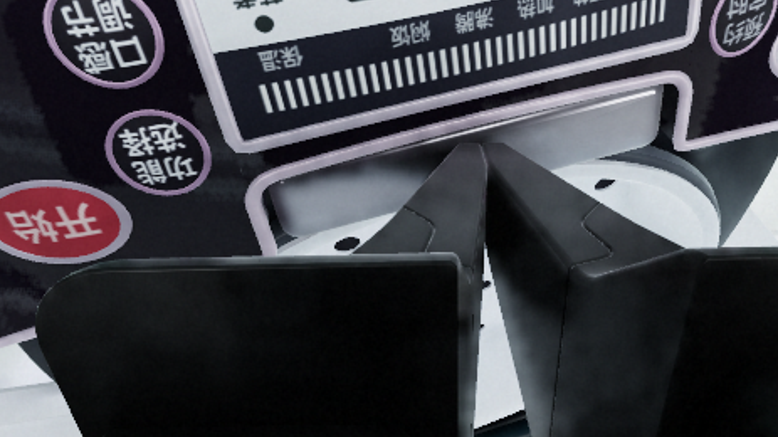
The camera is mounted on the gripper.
The lateral and vertical move bringing the gripper in line with the spot at pixel (358, 234) is 1.4 inches to the left and 3.1 inches down.
The forward distance from the fingertips along the gripper's pointing direction to the spot at pixel (358, 234) is 3.6 inches.
